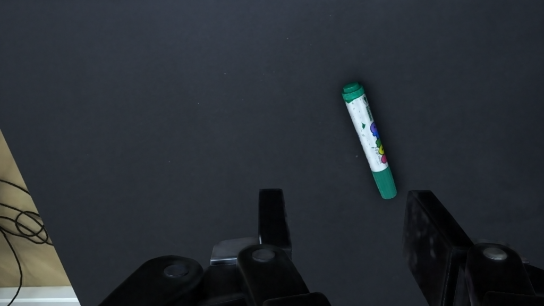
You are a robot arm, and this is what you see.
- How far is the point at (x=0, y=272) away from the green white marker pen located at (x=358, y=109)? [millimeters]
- It's about 1666 mm.
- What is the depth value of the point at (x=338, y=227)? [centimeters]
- It's roughly 60 cm from the lens.
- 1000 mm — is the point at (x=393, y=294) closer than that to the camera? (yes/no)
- Yes
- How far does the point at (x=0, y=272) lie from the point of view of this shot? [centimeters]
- The point at (x=0, y=272) sits about 183 cm away.
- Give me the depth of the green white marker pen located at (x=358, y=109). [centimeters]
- Somewhere near 51 cm.
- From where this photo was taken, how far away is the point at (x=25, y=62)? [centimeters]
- Maybe 59 cm.
